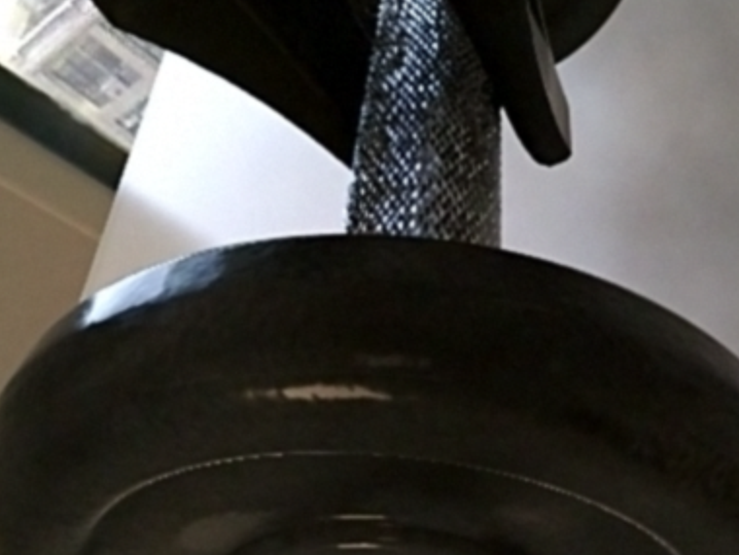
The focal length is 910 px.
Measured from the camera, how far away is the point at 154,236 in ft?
1.516

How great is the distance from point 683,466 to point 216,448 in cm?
3.8

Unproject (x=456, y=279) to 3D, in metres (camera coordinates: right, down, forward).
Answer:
(0.007, 0.000, 0.071)

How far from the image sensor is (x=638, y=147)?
0.253 m

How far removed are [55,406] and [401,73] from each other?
9.4cm

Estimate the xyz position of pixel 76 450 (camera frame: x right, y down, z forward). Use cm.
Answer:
(-2.5, 1.5, 7.9)

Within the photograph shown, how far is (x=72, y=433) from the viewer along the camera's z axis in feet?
0.257

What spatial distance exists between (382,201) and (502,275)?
61mm

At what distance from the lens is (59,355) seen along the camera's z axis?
8.0 cm

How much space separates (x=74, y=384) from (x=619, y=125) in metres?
0.216

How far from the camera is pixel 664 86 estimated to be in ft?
0.845

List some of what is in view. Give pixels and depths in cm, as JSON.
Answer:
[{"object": "black plate", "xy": [152, 530], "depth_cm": 9.3}]

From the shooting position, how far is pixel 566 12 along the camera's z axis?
0.748ft

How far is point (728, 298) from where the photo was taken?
0.681 feet

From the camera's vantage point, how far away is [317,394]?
70 millimetres
